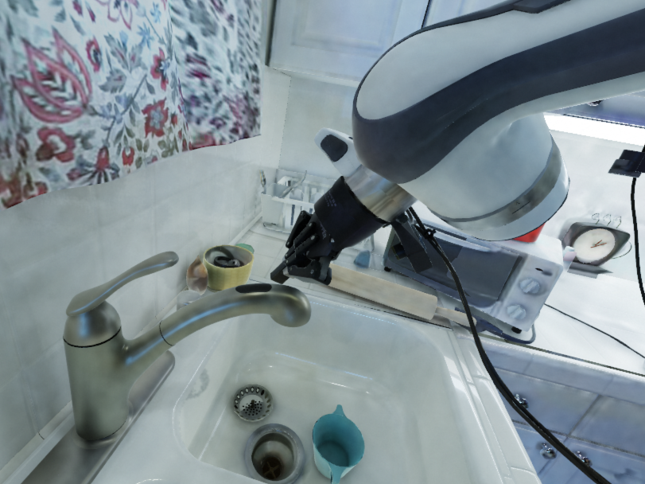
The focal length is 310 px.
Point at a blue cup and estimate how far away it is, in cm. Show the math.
Location: (348, 441)
Edges: (315, 462), (359, 429)
Size in pixels = √((359 - 315)² + (462 - 429)²) = 55 px
Physical size ≈ 10.0 cm
Depth = focal length × physical size / size in pixels = 310 × 10.0 / 55 = 56.4 cm
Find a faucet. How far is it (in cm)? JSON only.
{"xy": [112, 380], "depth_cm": 33.2}
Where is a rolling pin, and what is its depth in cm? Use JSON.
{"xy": [421, 309], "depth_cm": 68.6}
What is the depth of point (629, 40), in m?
0.112
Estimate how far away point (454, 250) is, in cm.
74.5
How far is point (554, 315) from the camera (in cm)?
82.0
